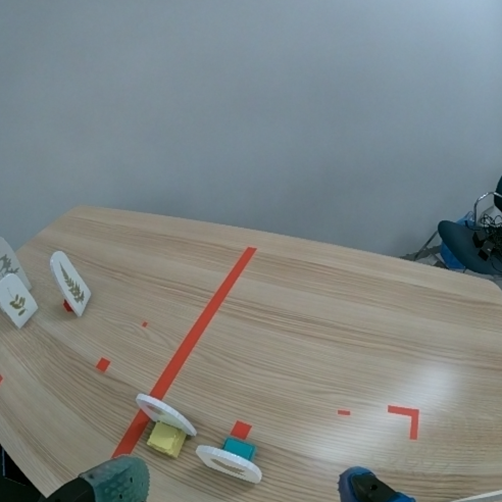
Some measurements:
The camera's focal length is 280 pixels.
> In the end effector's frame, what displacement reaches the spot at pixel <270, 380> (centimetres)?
Measured from the fingertips in gripper coordinates, the spot at pixel <270, 380> lies 0.9 centimeters to the right, 12.6 centimeters down and 21.8 centimeters forward.
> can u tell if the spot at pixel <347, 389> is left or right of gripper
The spot at pixel <347, 389> is positioned to the gripper's right.
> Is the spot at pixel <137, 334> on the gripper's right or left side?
Relative to the end effector, the spot at pixel <137, 334> falls on the left.
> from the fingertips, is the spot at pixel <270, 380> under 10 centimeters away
no
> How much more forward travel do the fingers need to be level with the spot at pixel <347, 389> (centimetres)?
Counting only the direction the gripper points, the spot at pixel <347, 389> is ahead of the jaw tips by 20.3 centimeters.
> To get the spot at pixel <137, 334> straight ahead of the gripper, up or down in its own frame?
In the end effector's frame, pointing straight at the spot at pixel <137, 334> requires the gripper to move down.
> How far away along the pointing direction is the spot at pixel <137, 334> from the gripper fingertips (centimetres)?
The gripper's remaining advance to be level with the spot at pixel <137, 334> is 27.5 centimeters.
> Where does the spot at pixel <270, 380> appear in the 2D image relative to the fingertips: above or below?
The spot at pixel <270, 380> appears above the fingertips in the 2D image.
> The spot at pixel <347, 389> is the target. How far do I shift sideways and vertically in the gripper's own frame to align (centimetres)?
The sideways and vertical offset from the gripper's axis to the spot at pixel <347, 389> is 10.4 centimeters to the right and 13.4 centimeters down.
